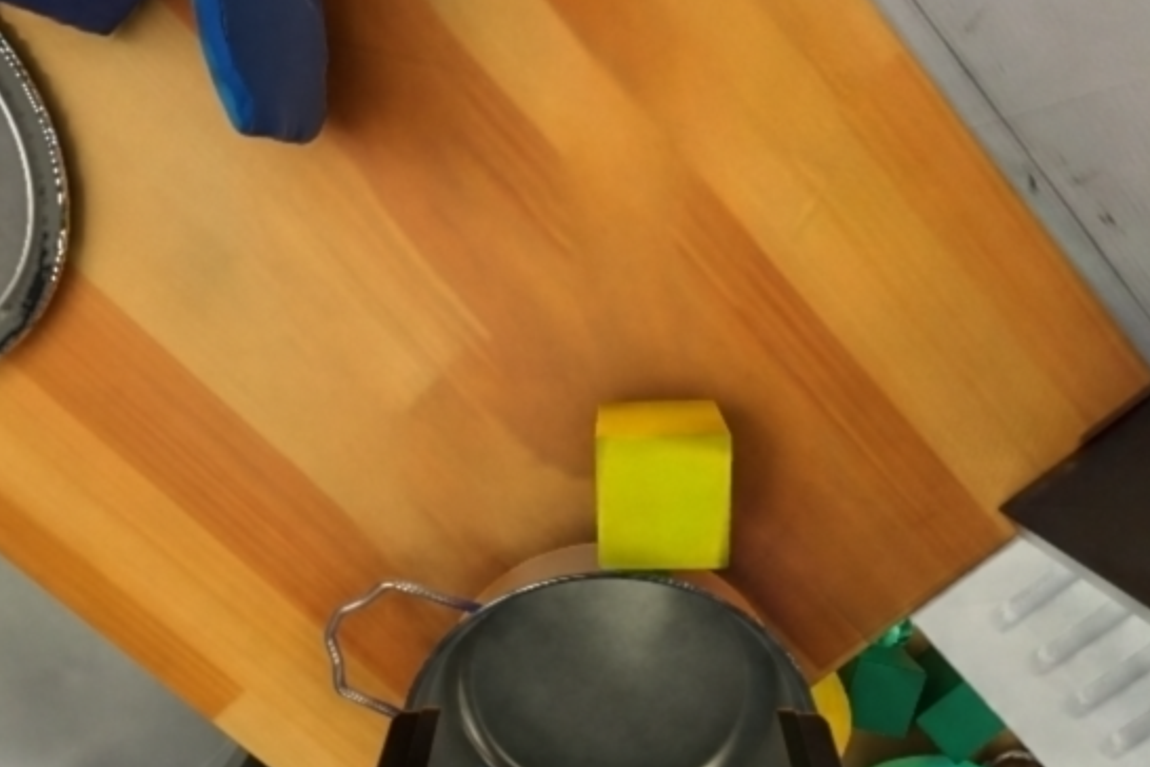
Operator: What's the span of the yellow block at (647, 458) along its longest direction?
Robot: Approx. 4 cm.
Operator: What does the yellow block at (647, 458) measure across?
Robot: Approx. 3 cm.
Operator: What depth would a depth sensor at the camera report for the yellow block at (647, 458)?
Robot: Approx. 15 cm.
